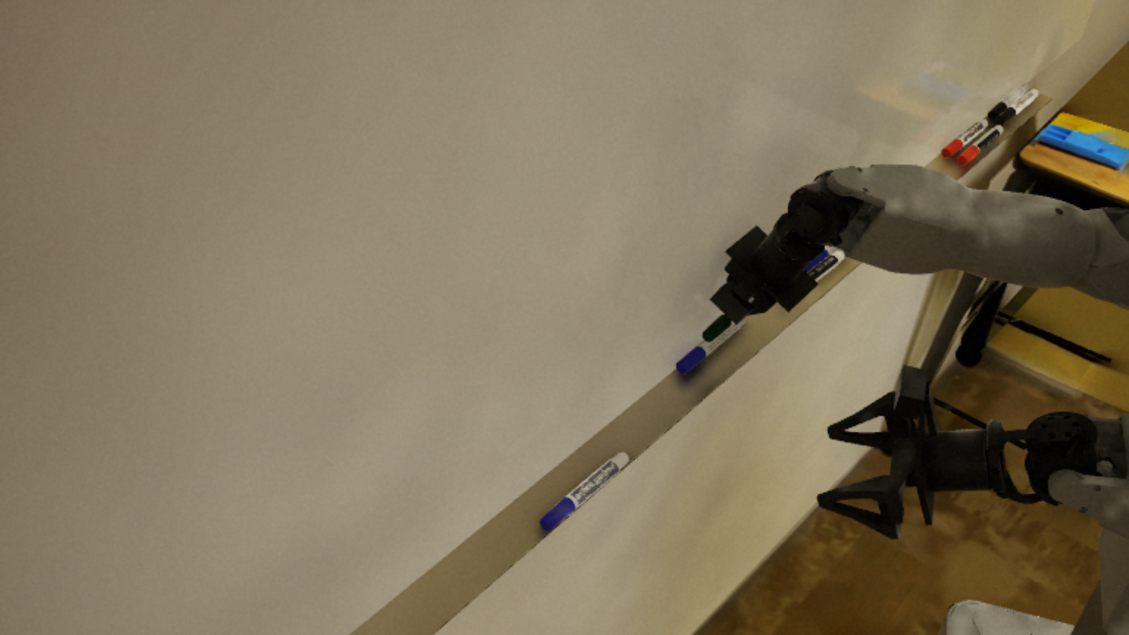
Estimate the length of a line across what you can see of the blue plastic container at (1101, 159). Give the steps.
Physical span ≈ 14.6 cm
Edges: (1041, 134), (1124, 166)
Apparent span = √((1124 - 1041)² + (166 - 134)²) = 89 px
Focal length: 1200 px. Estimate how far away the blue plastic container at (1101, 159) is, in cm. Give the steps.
Distance = focal length × physical span / apparent span = 1200 × 14.6 / 89 = 196.9 cm
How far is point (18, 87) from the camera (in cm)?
64.1
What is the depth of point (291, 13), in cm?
76.3
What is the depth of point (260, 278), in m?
0.85
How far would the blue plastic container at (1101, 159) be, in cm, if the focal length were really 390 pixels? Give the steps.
Distance = focal length × physical span / apparent span = 390 × 14.6 / 89 = 64.0 cm
